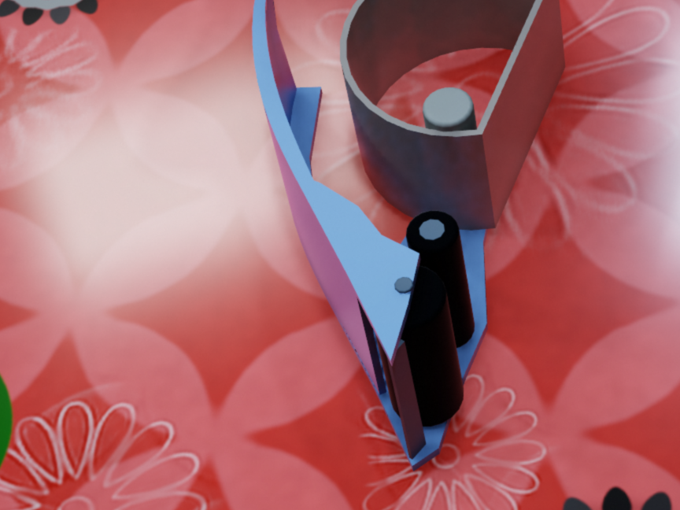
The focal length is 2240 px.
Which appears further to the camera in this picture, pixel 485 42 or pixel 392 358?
pixel 485 42

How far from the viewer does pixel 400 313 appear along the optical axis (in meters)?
0.588

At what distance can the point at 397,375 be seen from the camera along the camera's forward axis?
59.3 centimetres

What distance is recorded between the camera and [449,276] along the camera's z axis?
61.7cm

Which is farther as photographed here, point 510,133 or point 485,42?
point 485,42

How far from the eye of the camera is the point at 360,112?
65.3cm

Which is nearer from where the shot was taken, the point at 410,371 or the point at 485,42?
the point at 410,371

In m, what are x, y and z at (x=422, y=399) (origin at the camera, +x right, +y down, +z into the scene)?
(0.023, 0.040, 0.618)

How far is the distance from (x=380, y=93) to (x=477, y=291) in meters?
0.081

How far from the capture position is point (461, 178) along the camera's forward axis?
2.129ft

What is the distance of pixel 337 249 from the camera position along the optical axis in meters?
0.604

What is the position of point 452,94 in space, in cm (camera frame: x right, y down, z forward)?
(3.2, -4.6, 63.9)

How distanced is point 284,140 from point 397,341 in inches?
3.00

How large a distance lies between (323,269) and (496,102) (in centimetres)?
6.8

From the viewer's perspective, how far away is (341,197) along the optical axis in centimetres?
61.4

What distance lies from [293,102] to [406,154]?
71 millimetres

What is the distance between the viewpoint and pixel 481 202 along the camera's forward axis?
0.658 m
